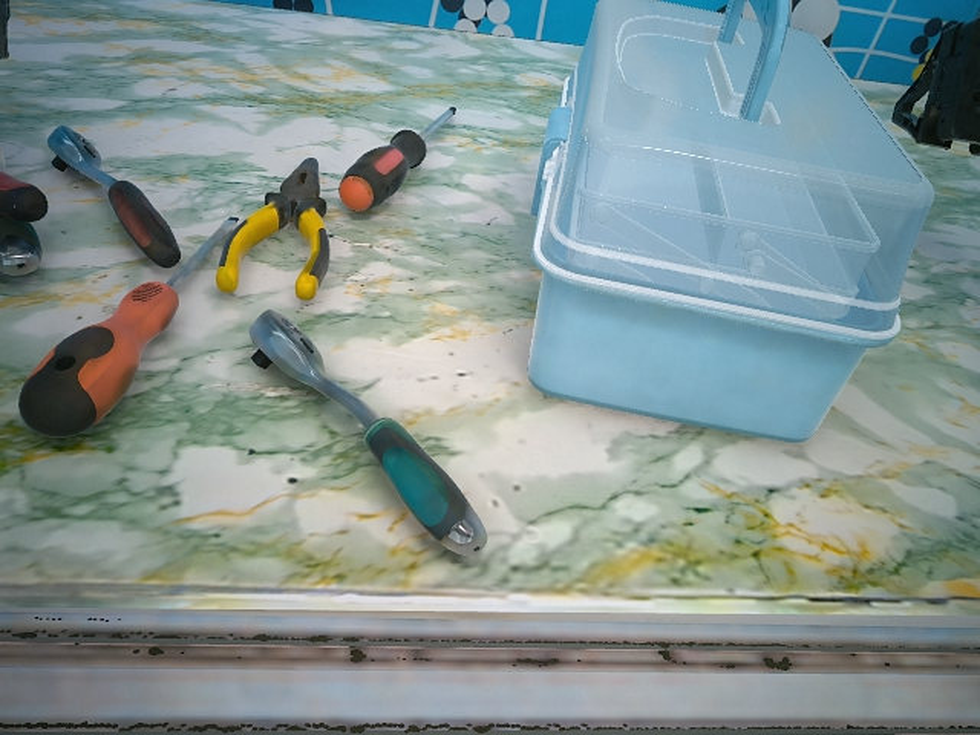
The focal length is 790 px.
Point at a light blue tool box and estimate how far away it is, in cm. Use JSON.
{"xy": [743, 267], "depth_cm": 31.3}
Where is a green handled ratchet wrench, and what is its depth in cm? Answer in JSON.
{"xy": [444, 515], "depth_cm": 28.2}
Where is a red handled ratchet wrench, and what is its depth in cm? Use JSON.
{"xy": [143, 219], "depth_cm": 40.8}
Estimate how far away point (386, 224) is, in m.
0.484
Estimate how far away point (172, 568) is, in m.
0.272
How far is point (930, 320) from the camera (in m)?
0.483
